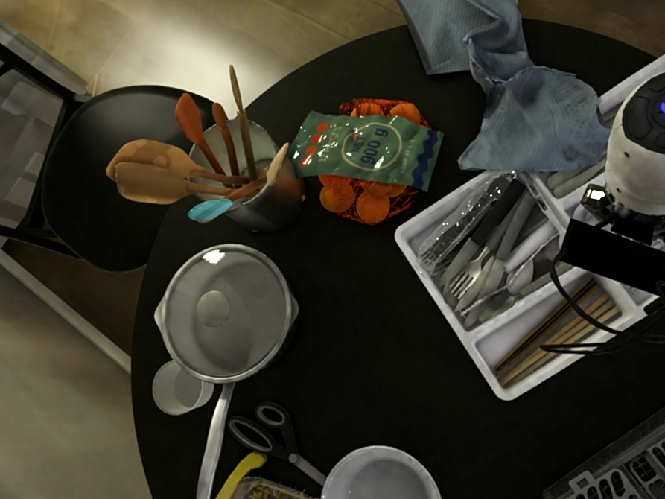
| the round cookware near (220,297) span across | 20.1 centimetres |
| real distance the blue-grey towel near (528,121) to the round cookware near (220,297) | 51.1 centimetres |
